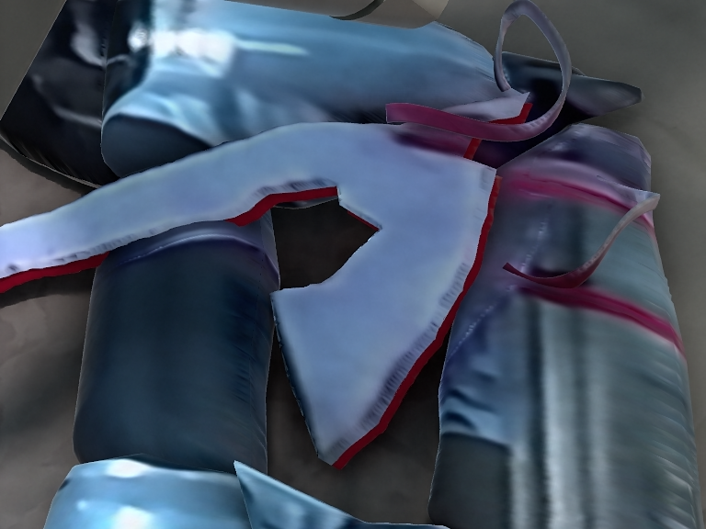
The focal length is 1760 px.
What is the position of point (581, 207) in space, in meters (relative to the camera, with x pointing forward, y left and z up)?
(0.420, -0.054, 0.014)

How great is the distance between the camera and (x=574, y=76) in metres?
0.443

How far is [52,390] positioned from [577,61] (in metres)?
0.169

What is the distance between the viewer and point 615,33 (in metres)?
0.481

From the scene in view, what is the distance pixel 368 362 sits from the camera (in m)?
0.389

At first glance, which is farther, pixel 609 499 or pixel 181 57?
pixel 181 57

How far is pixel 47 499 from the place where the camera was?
386mm

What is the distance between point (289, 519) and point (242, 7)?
0.470 feet

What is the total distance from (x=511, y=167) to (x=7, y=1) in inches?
12.95

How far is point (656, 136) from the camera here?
1.499 ft

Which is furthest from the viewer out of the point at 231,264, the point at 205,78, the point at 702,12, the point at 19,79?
the point at 702,12

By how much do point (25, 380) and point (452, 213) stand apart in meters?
0.106

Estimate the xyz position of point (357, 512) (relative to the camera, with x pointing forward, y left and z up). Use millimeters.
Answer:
(385, -1, -54)

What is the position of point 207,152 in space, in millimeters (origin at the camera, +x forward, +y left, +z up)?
(407, 34, 26)

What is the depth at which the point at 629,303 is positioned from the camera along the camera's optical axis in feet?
1.325

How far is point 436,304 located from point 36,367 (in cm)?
9.4

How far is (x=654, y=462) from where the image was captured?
377 millimetres

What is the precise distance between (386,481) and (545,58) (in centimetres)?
14.1

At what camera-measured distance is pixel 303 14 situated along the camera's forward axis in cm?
43.4

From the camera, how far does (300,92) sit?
425 mm

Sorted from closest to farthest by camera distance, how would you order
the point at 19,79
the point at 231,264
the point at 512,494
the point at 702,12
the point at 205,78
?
the point at 19,79 < the point at 512,494 < the point at 231,264 < the point at 205,78 < the point at 702,12

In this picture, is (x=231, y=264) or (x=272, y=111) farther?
(x=272, y=111)

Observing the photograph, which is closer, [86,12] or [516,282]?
[516,282]
